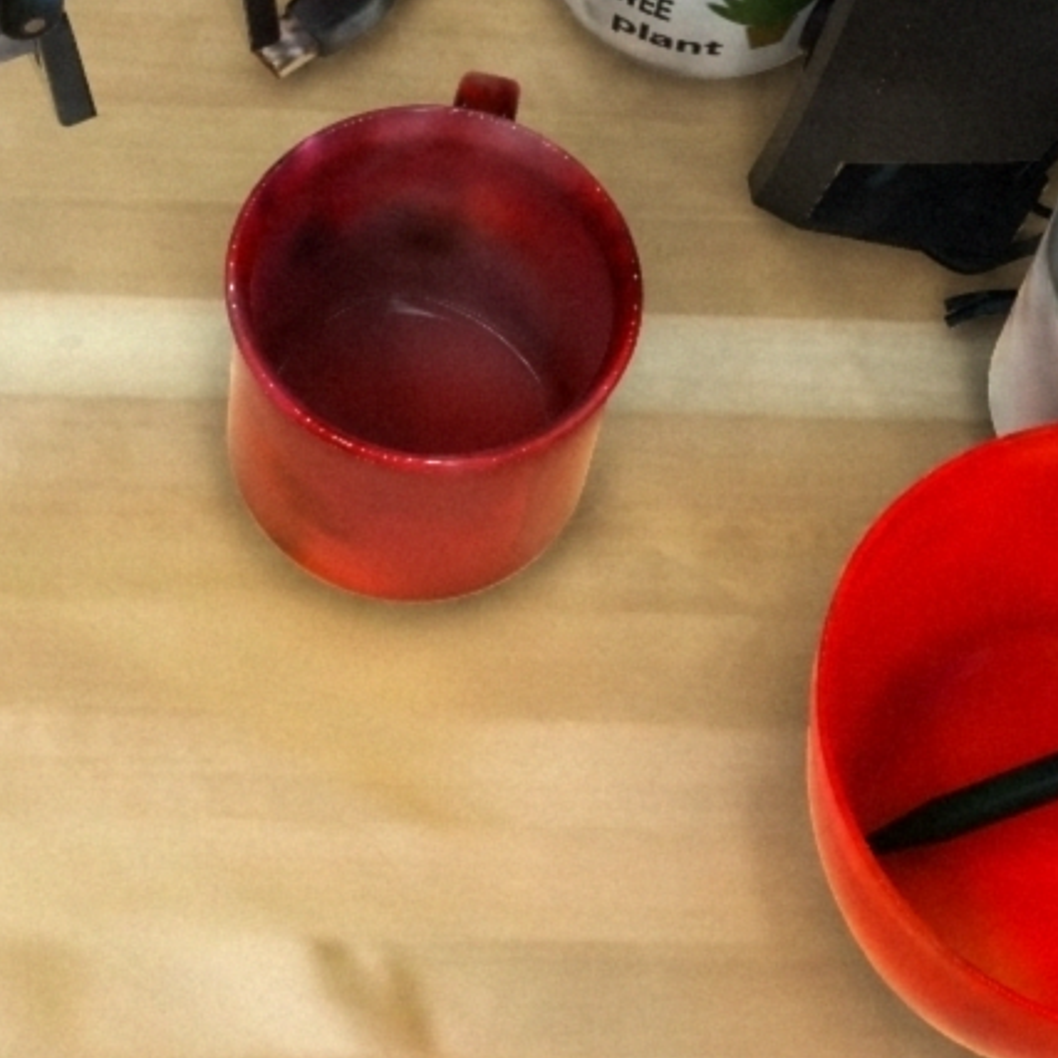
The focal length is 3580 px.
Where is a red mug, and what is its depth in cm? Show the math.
Pixel: (434, 462)
Endpoints: (428, 104), (442, 601)
Apparent size = √((442 − 428)² + (601 − 104)²) = 497 px
True size ≈ 11.0 cm
Depth = focal length × true size / apparent size = 3580 × 11.0 / 497 = 79.2 cm
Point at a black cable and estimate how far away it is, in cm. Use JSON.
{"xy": [303, 30], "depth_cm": 86.7}
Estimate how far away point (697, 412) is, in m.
0.836
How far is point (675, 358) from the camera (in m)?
0.842
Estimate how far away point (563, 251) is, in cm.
79.1
